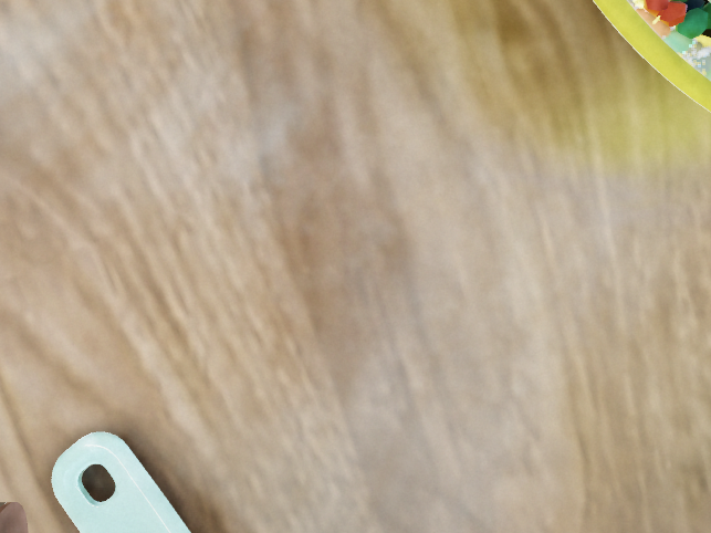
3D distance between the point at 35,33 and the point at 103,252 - 0.052 meters.
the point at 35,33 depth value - 0.173 meters.
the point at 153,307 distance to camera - 0.185 meters.
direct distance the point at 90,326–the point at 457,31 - 0.115 meters.
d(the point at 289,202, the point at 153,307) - 0.042 meters.
